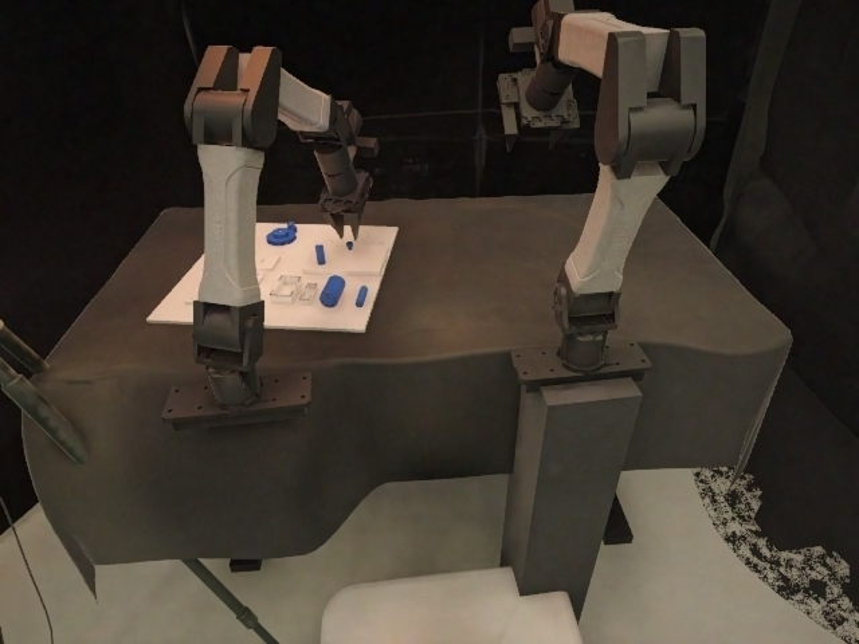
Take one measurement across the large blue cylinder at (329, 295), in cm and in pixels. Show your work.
Real span ≈ 6.5 cm
Edges: (324, 307), (340, 276)
Apparent span = √((340 − 324)² + (307 − 276)²) = 35 px
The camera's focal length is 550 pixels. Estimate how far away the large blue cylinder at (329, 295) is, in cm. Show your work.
Distance from the camera = focal length × real span ÷ apparent span = 550 × 6.5 ÷ 35 = 102.1 cm
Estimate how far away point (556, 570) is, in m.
1.04
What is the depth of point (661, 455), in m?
1.03
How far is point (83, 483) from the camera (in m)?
0.82
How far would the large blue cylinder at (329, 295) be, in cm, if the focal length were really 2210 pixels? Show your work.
Distance from the camera = focal length × real span ÷ apparent span = 2210 × 6.5 ÷ 35 = 410.4 cm
